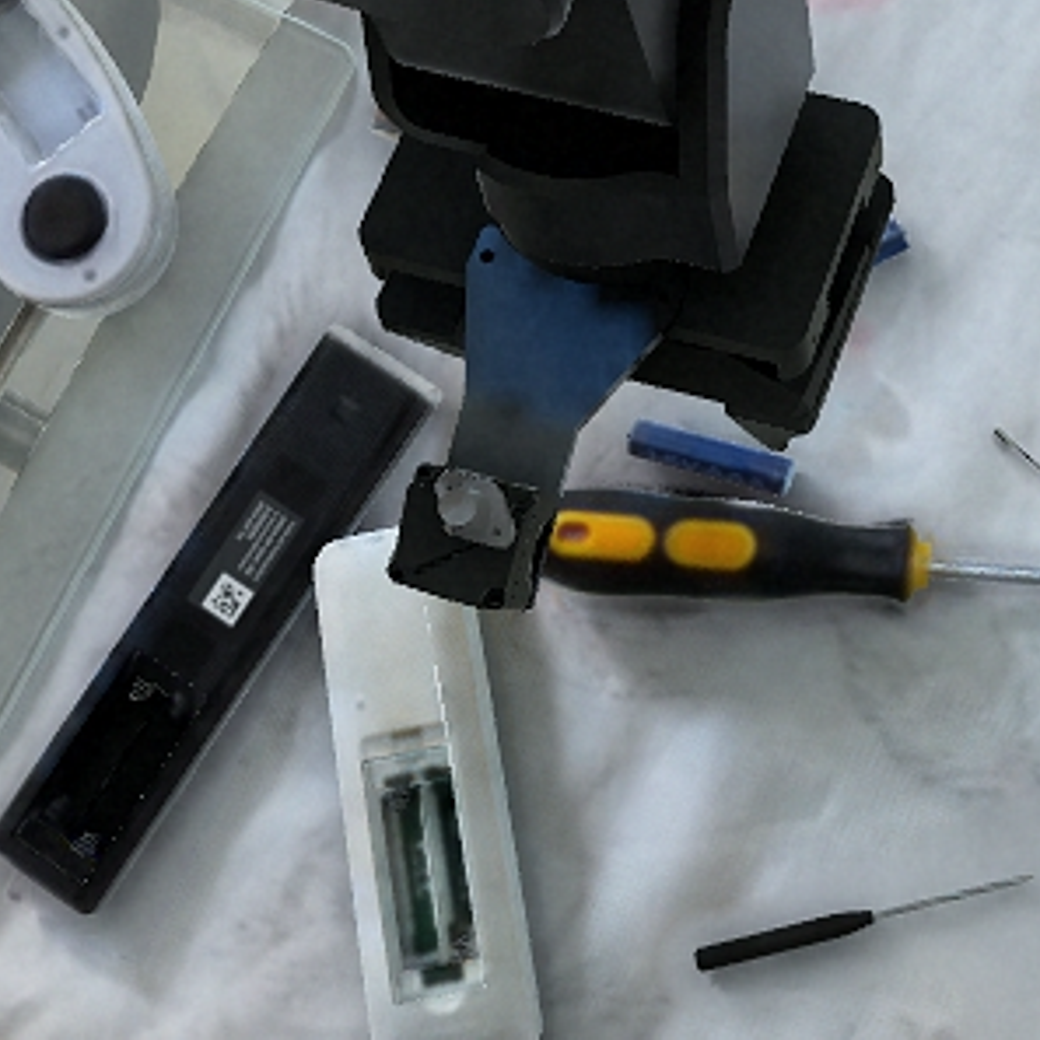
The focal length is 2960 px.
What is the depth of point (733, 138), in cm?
58.1
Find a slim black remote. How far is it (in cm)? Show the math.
Position in the image: (127, 716)
Edges: (36, 885), (388, 357)
Apparent size = sqrt((388 - 36)**2 + (885 - 357)**2) = 635 px
Physical size ~ 16.3 cm
Distance = focal length * physical size / apparent size = 2960 * 16.3 / 635 = 76.0 cm
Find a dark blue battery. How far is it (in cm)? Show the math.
Position in the image: (765, 463)
Edges: (628, 434), (790, 479)
Apparent size = sqrt((790 - 628)**2 + (479 - 434)**2) = 168 px
Physical size ~ 4.5 cm
Distance = focal length * physical size / apparent size = 2960 * 4.5 / 168 = 79.3 cm
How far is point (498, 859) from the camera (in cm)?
74.5
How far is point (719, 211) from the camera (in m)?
0.591
